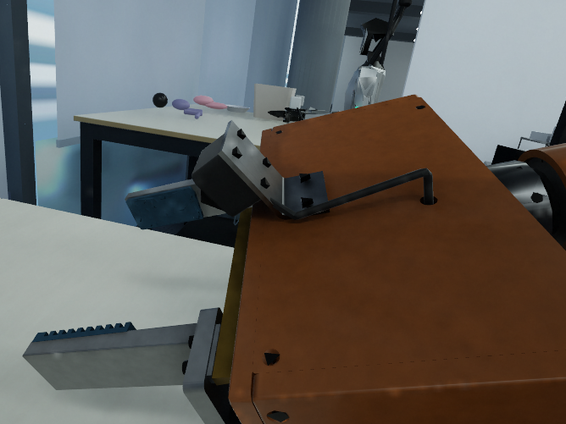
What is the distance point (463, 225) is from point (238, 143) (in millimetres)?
79

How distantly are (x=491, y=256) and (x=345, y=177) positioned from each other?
6.2 cm

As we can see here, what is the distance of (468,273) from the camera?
0.335ft

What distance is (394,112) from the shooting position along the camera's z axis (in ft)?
0.62

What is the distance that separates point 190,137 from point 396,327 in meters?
1.07

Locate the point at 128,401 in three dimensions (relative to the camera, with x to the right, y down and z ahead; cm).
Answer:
(-8.6, 10.4, 20.1)

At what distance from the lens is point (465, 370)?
83 millimetres

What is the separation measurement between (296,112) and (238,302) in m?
1.48

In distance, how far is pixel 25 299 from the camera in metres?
0.26

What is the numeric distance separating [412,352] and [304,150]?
0.11m

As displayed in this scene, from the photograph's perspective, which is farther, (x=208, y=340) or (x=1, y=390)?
(x=1, y=390)

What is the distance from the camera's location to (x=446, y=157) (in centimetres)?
14.7

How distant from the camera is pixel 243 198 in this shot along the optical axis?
0.13m

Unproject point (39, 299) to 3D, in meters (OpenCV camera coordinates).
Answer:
(-0.185, 0.066, 0.263)

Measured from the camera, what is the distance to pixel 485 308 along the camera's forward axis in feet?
0.31

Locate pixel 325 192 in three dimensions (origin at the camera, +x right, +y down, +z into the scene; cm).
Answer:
(1.6, -0.8, 14.3)

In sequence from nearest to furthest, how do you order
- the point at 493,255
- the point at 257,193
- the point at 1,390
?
the point at 493,255 → the point at 257,193 → the point at 1,390

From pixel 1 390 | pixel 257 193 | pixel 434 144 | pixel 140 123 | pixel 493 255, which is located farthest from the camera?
pixel 140 123

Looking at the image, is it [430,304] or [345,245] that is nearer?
[430,304]

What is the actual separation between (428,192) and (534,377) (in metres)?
0.06

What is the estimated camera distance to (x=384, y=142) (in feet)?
0.55

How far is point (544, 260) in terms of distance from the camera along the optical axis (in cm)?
10.1

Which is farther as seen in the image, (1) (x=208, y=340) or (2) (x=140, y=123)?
(2) (x=140, y=123)
